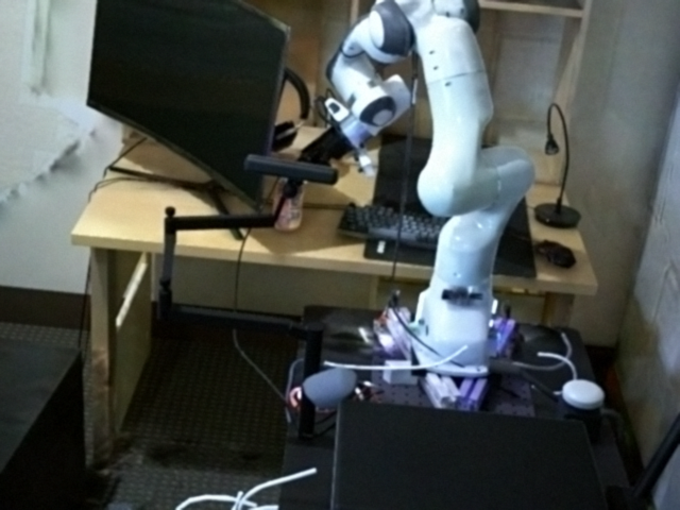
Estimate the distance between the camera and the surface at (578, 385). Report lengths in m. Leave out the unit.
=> 2.01
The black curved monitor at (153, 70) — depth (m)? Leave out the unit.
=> 2.70
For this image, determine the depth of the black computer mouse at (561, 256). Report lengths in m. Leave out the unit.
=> 2.60
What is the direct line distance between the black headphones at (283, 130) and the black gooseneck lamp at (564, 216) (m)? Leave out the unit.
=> 0.75
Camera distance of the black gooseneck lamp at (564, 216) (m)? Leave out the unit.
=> 2.83
